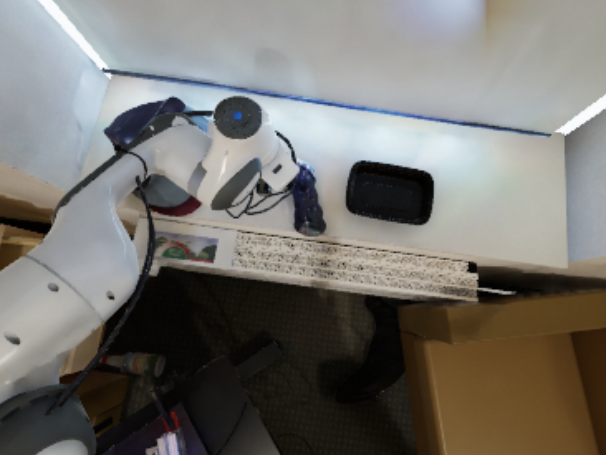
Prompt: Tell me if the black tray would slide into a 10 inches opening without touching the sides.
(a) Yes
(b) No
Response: a

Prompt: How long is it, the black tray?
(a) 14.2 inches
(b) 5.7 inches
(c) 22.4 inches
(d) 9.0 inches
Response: d

